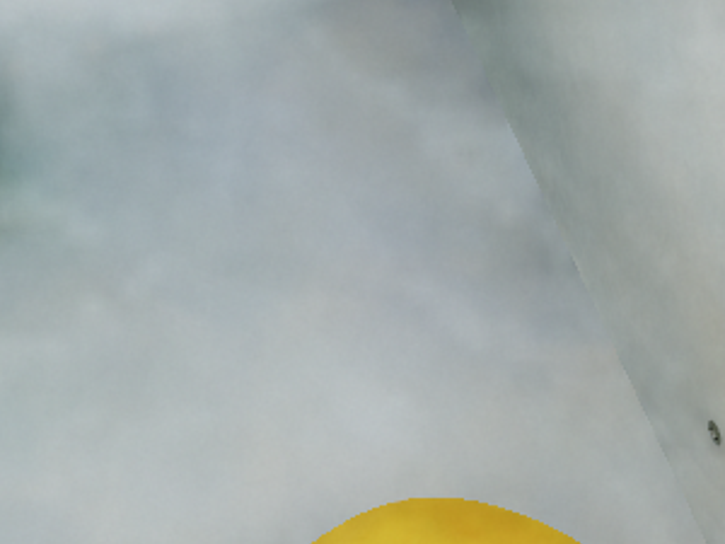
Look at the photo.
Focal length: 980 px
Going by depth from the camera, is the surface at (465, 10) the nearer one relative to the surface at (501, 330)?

No

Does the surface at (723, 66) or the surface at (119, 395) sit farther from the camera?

surface at (119, 395)

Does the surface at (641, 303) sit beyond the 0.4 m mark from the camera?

No

